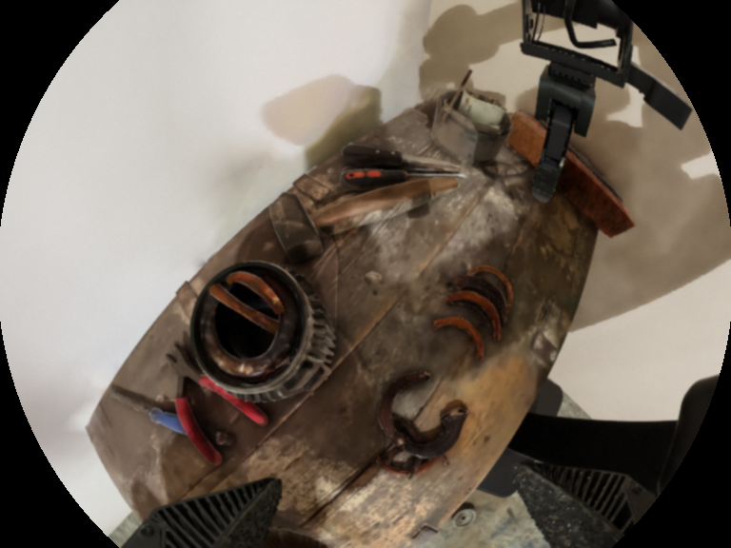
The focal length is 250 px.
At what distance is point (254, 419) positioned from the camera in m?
0.253

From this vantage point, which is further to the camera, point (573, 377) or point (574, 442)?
point (573, 377)

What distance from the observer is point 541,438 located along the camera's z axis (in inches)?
20.52

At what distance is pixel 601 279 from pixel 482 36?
2.474 ft

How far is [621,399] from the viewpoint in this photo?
0.709 meters

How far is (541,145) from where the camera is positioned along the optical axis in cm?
38.3

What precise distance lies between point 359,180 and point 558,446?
2.676ft

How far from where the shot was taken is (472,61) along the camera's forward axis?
41.6cm

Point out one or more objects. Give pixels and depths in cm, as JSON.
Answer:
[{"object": "grey finned motor stator", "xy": [227, 328], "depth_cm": 22.1}, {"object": "hammer", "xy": [294, 222], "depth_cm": 32.8}, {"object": "black handled knife", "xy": [349, 152], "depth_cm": 39.9}, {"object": "red handled pliers", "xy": [190, 428], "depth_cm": 22.8}]

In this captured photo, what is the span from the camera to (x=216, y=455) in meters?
0.232

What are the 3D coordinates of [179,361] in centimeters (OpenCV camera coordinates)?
(-25.5, 12.0, 26.9)

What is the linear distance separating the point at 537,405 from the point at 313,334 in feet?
3.709

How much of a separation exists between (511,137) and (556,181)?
0.322m

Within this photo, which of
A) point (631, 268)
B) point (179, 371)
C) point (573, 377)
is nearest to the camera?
point (179, 371)

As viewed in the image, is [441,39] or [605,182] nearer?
[605,182]

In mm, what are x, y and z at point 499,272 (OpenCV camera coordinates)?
(199, -2, 343)

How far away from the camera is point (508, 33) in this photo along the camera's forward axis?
0.300m

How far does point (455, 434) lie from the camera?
251 millimetres
